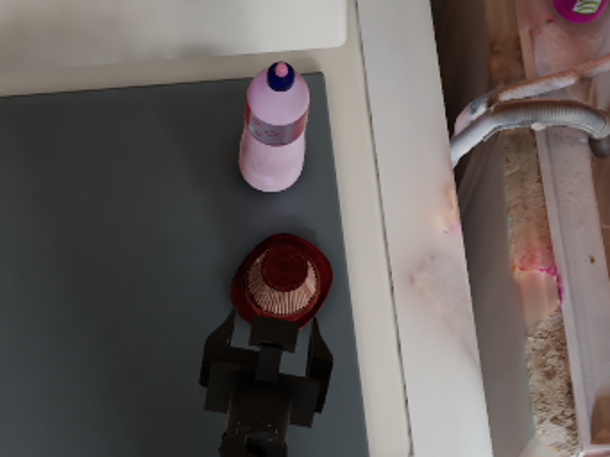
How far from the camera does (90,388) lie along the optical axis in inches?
82.29

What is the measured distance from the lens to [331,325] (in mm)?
2128

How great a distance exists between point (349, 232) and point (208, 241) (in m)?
0.148

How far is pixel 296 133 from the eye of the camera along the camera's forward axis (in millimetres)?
2029

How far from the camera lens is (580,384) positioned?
2.289m

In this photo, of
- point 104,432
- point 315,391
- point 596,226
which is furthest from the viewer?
point 596,226

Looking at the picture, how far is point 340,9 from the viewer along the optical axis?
221.8cm

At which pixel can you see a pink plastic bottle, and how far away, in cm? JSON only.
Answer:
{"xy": [272, 158], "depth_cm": 207.8}

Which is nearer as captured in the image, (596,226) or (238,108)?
(238,108)

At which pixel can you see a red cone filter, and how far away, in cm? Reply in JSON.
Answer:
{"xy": [276, 262], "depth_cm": 207.4}

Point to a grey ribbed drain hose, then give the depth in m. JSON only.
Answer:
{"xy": [584, 115], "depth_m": 2.316}

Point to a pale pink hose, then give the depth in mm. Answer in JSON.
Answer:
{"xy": [593, 70], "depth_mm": 2371}

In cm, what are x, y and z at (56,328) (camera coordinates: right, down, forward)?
(-25.1, 10.1, 210.7)

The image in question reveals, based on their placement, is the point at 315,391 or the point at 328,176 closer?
the point at 315,391

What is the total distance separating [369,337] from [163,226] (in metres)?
0.240

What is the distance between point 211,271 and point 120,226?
0.105 m

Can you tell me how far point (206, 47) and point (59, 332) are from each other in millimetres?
348

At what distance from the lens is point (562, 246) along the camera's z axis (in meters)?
2.339

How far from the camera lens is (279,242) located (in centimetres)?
214.5

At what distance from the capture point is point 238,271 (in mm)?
2133

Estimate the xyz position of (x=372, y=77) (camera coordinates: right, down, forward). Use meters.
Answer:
(0.072, -0.160, 2.225)
